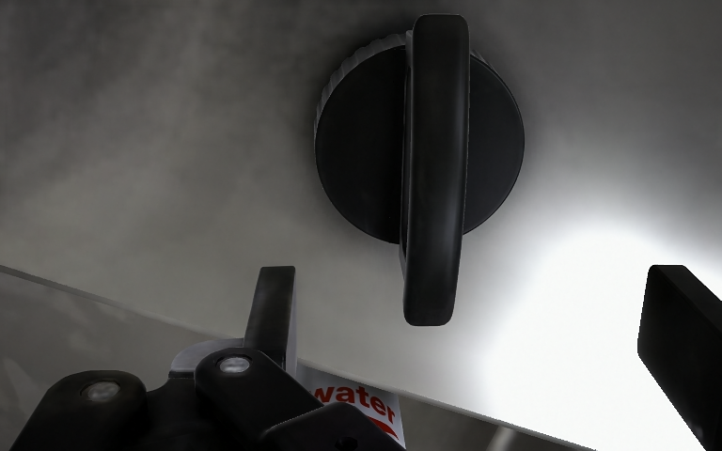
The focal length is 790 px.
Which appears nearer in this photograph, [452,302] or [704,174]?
[452,302]

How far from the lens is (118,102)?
0.264 metres

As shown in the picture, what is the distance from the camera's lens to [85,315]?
57.1 cm

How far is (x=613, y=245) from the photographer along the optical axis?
0.292 metres

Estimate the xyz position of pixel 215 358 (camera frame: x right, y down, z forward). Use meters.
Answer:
(-0.022, 0.020, 0.119)

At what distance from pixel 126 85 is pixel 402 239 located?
0.106 metres

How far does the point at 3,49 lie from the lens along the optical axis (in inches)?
10.09

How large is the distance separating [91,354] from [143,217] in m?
0.343

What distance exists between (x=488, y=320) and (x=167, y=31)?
0.157 metres

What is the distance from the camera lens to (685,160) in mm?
280

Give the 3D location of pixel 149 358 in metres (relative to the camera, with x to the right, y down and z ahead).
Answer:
(-0.158, 0.100, 0.588)

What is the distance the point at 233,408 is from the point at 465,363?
212 mm

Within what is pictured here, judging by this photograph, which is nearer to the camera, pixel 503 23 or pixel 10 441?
pixel 503 23

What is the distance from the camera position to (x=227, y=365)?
0.116m

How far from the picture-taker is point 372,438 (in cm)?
9.4

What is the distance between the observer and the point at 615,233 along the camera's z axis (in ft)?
0.952

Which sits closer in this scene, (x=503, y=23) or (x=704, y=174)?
(x=503, y=23)
